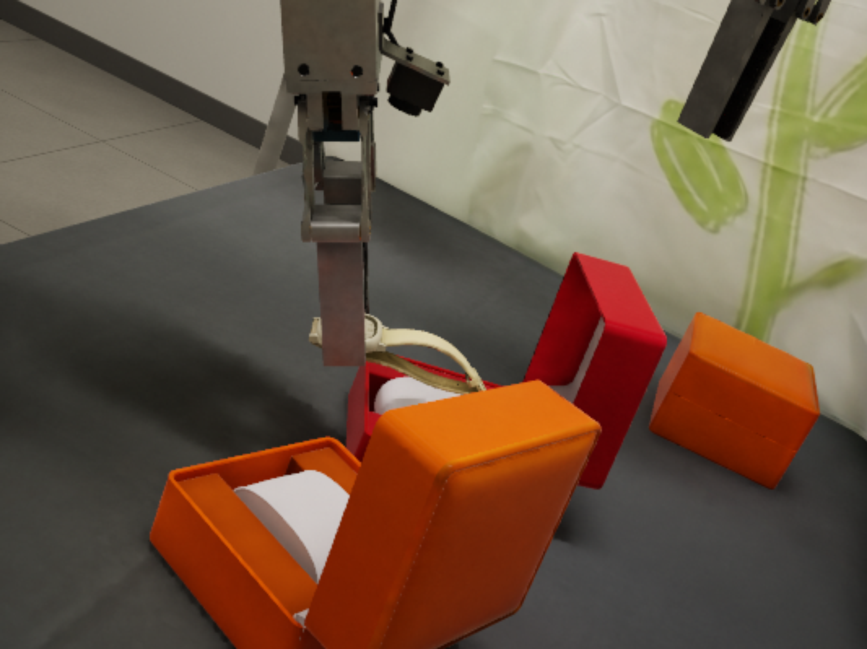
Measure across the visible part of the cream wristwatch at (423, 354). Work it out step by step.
True size ≈ 2.7 cm
Edges: (414, 378), (432, 333)
Size in the image = √((432 − 414)² + (378 − 333)²) = 48 px
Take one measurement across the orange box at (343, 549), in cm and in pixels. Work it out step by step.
True size ≈ 17.3 cm
Edges: (192, 592), (577, 485)
Size in the image = √((577 − 192)² + (592 − 485)²) = 400 px
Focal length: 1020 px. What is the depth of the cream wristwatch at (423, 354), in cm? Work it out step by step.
Depth = focal length × true size ÷ size in the image = 1020 × 2.7 ÷ 48 = 57.4 cm
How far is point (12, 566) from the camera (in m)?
0.420
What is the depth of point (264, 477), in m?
0.500
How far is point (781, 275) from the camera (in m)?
0.905
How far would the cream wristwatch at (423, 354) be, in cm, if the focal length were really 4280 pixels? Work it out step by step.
Depth = focal length × true size ÷ size in the image = 4280 × 2.7 ÷ 48 = 240.8 cm
